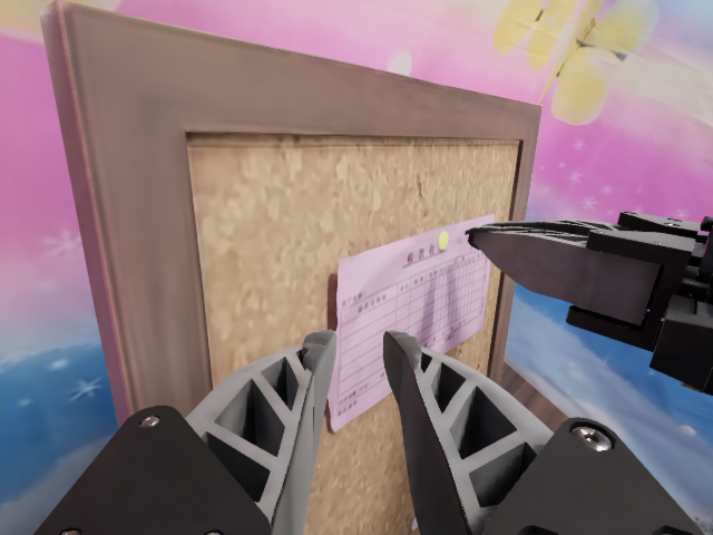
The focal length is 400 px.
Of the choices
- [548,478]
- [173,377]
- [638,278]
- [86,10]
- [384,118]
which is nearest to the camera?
[548,478]

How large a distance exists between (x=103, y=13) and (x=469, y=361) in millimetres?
295

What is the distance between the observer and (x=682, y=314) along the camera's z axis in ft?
0.36

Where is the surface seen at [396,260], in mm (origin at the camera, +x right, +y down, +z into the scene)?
(19, -4, 196)

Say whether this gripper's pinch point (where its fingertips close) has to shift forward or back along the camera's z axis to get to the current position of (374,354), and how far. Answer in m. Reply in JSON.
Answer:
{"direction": "forward", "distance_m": 0.075}

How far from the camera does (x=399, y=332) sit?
0.12m

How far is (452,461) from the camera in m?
0.06

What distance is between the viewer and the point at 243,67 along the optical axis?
11.2cm

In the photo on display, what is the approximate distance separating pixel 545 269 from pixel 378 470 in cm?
15.0

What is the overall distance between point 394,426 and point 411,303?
77 mm

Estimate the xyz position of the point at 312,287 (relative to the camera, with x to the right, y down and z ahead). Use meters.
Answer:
(-0.017, 0.008, 0.159)

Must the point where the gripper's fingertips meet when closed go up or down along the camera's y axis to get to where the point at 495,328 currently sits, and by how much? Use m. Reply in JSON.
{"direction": "down", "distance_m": 0.024}

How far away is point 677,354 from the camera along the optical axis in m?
0.11

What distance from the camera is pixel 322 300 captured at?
0.17 m

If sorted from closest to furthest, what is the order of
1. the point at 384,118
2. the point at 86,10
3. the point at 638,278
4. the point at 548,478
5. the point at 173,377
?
the point at 548,478 < the point at 86,10 < the point at 173,377 < the point at 638,278 < the point at 384,118

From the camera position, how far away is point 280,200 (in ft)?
0.45

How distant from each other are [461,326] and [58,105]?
0.24 metres

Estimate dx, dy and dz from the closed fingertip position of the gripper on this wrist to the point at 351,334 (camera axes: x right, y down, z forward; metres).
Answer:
(-0.003, 0.003, 0.055)

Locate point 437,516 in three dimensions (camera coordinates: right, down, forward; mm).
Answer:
(13, 41, 66)

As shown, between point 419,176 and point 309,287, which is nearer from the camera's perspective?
point 309,287

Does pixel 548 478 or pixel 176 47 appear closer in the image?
pixel 548 478

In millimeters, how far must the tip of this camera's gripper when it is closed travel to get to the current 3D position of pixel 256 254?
48

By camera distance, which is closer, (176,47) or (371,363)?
(176,47)

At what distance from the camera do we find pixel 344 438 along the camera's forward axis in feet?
0.65

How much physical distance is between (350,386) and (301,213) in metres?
0.09

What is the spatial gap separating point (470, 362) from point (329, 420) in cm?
16.3

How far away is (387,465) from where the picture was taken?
0.24 m
